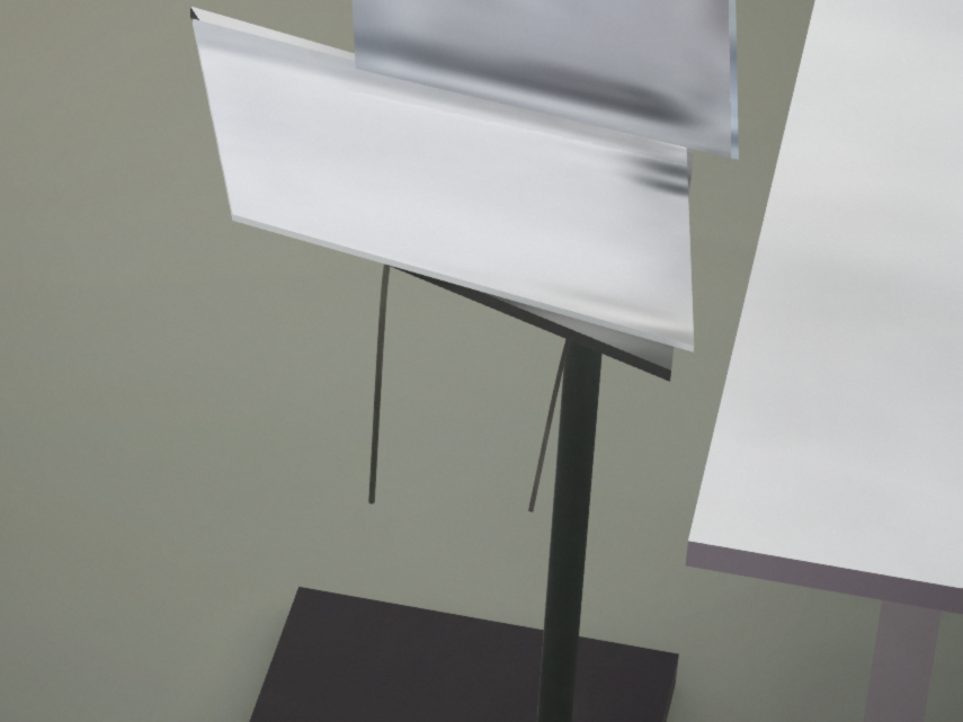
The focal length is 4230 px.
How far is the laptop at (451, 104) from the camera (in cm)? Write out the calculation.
True size ≈ 44.0 cm
Edge pixels: (209, 104), (737, 104)
Apparent size = 737 - 209 = 528 px
Depth = focal length * true size / apparent size = 4230 * 44.0 / 528 = 352.5 cm
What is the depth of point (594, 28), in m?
3.48
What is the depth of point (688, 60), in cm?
346.7
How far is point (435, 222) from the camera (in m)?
3.41
